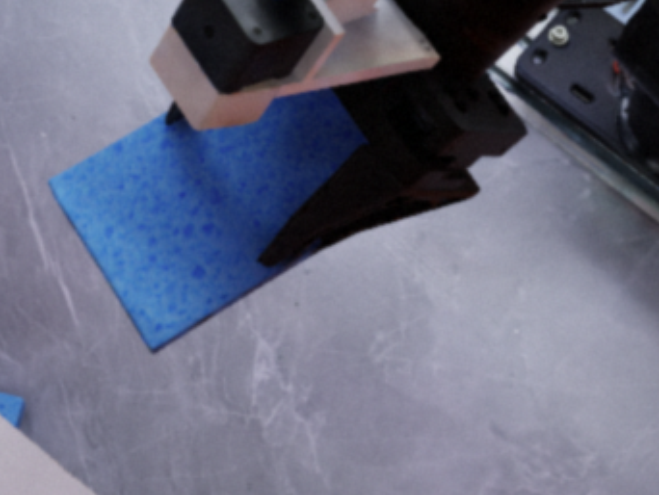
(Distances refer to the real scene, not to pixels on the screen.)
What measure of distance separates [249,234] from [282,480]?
1.251 feet

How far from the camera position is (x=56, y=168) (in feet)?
3.43

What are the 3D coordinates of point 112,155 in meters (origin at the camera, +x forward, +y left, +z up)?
(0.637, 0.080, 0.034)

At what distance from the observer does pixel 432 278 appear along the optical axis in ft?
3.40

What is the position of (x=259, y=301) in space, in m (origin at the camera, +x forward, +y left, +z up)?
(1.023, 0.042, -0.032)

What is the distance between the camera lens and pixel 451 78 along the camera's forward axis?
59.0cm

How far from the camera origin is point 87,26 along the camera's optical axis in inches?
42.60

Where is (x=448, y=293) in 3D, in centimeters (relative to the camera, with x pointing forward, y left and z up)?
(103.5, -7.1, -2.8)

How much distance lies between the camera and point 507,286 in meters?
1.04

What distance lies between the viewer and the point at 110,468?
0.98m

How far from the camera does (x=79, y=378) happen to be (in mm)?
997

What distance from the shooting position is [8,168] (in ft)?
3.42

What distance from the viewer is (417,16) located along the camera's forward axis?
0.57 metres
